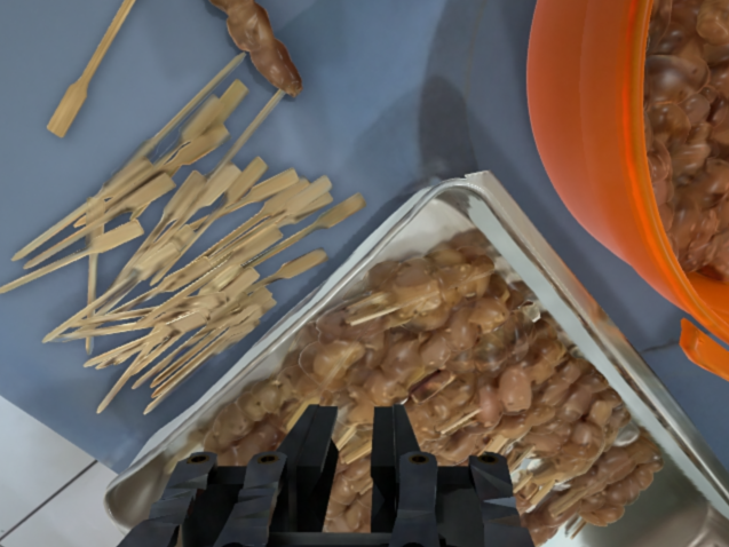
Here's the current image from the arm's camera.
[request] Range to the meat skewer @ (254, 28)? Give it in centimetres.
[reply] 26.6 centimetres
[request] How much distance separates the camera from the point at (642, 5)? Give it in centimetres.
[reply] 15.4 centimetres
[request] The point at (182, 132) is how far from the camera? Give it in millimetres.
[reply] 289 millimetres
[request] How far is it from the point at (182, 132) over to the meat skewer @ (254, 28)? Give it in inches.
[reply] 2.8 inches
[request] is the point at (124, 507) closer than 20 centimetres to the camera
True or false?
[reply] False
